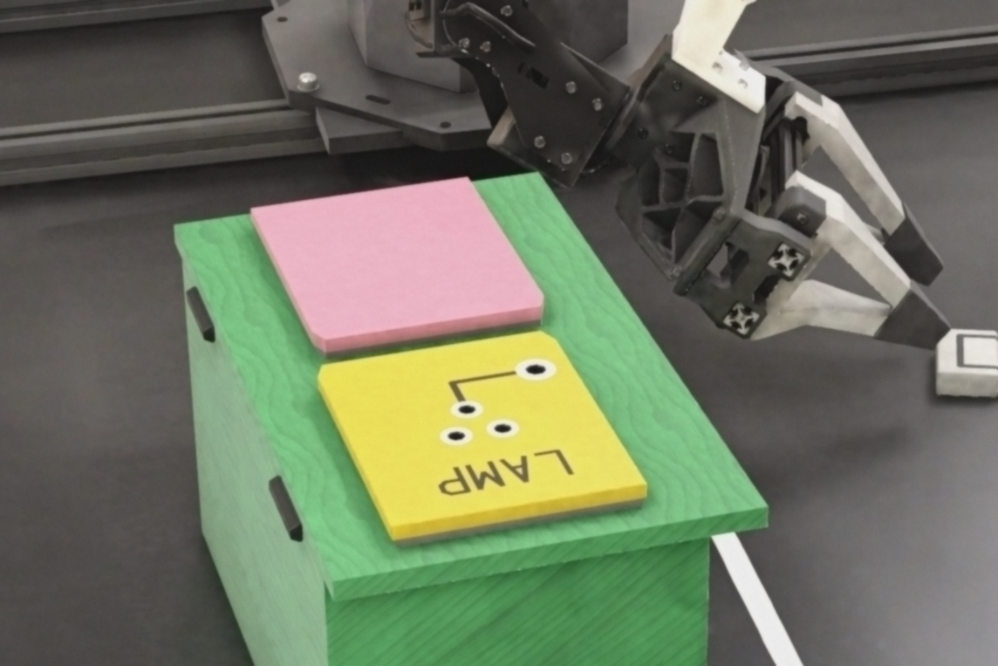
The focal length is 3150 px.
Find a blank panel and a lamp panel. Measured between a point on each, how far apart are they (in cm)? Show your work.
Blank panel: pixel (419, 232), depth ≈ 109.6 cm
Lamp panel: pixel (441, 442), depth ≈ 97.5 cm
Gap in the image plane ≈ 7.3 cm
Depth gap = 109.6 - 97.5 = 12.1 cm
Total distance = √(gap in the image plane² + depth gap²) = √(7.3² + 12.1²) = 14.1 cm
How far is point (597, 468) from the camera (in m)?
0.960
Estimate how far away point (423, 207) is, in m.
1.113
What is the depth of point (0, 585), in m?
1.149
